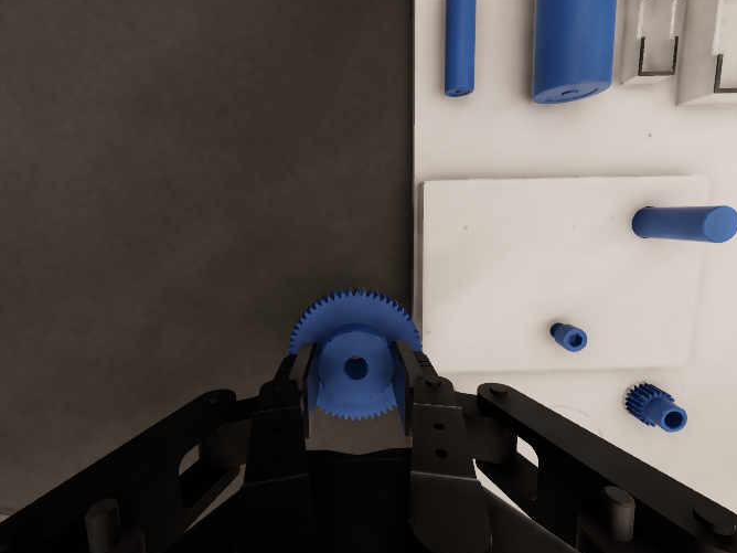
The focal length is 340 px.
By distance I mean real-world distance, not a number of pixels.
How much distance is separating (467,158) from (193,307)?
18.1cm

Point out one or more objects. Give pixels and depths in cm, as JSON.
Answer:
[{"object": "small blue gear", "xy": [661, 412], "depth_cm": 20.2}, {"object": "large blue gear", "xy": [371, 319], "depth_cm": 15.5}, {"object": "blue peg", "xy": [680, 229], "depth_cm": 16.1}, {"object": "thin blue cylinder", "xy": [459, 63], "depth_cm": 16.5}, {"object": "blue cylindrical fastener", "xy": [568, 331], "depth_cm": 18.0}]

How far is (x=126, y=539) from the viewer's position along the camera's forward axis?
0.07 m

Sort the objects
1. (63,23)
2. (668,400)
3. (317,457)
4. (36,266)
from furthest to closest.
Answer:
(668,400) → (36,266) → (63,23) → (317,457)

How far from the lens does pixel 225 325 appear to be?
20.3 centimetres

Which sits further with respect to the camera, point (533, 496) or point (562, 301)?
point (562, 301)

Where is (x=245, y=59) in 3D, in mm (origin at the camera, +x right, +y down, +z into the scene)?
(-68, -119, 176)

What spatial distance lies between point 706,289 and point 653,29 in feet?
0.49

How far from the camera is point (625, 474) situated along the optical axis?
7.4 centimetres

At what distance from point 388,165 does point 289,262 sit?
3.18 inches

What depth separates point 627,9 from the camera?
177 mm

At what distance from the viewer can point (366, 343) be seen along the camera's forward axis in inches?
5.75

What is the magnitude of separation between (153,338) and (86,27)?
0.579 feet

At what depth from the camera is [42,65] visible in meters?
0.17

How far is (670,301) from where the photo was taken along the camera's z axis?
0.643ft

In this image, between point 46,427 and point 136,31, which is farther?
point 46,427

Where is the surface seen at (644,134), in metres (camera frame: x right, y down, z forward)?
(0.152, -0.079, 0.192)

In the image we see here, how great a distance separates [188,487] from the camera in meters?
0.09
